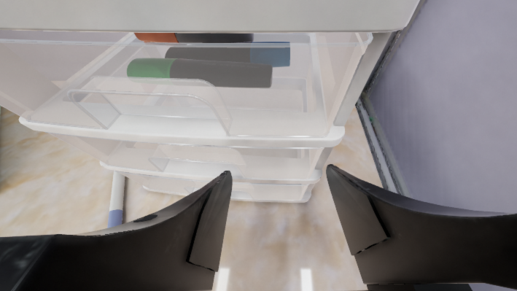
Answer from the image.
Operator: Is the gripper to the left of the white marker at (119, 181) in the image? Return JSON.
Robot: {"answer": false}
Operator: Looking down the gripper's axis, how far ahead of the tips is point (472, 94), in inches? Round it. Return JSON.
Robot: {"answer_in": 3}
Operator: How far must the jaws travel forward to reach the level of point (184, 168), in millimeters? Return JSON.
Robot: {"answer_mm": 14}
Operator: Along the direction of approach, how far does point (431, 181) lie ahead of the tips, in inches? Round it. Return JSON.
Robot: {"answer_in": 1}
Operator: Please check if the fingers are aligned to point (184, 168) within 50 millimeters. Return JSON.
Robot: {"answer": false}
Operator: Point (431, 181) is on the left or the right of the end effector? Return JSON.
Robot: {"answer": "right"}
